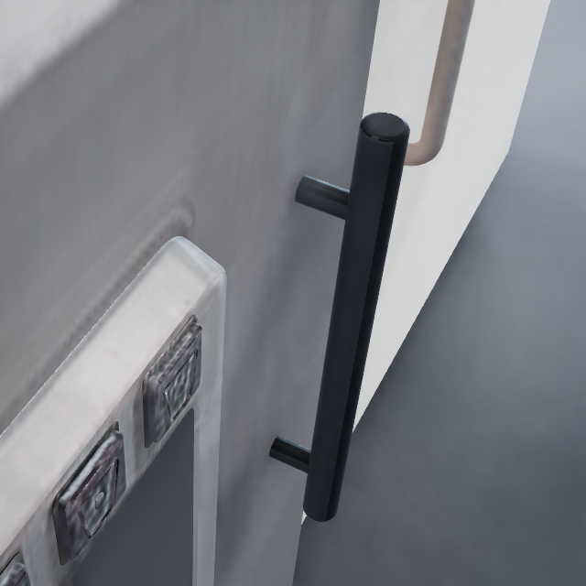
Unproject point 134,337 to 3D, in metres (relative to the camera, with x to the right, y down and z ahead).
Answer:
(-0.030, 0.008, 0.197)

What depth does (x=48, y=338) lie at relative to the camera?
0.18 metres

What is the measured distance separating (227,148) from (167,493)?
91mm

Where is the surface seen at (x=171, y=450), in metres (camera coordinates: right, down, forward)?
(-0.029, 0.037, 0.251)

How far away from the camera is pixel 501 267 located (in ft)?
2.64

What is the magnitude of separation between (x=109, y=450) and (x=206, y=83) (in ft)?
0.23

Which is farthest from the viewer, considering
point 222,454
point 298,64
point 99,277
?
point 222,454

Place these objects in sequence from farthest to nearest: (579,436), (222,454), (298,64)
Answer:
1. (579,436)
2. (222,454)
3. (298,64)

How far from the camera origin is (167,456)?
25.3 cm

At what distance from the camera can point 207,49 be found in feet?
0.65

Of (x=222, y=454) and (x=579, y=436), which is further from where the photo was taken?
(x=579, y=436)

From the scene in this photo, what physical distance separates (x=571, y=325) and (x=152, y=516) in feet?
1.80

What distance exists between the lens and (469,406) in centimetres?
70.7

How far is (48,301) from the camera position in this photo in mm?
175

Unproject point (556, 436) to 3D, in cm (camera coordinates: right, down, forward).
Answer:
(17.4, 9.4, 69.6)

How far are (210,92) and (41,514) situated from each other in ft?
0.28

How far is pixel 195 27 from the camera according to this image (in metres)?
0.19

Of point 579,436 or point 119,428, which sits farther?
point 579,436

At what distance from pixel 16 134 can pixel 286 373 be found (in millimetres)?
209

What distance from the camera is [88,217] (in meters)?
0.18

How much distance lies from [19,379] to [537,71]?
897 millimetres

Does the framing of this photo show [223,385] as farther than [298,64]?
Yes

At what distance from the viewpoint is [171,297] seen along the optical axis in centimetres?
20.6
